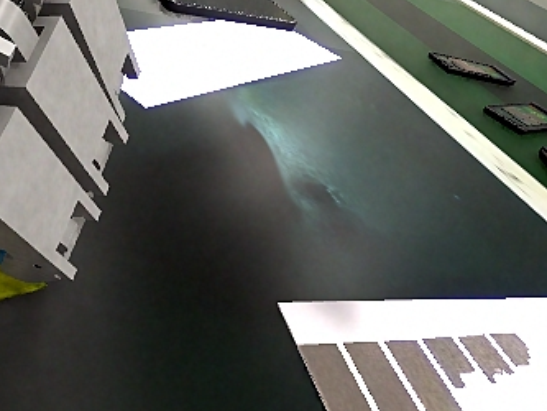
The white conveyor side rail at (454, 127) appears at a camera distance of 0.560 m.
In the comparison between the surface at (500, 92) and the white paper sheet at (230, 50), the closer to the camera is the white paper sheet at (230, 50).
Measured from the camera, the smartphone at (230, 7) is 0.589 m away.
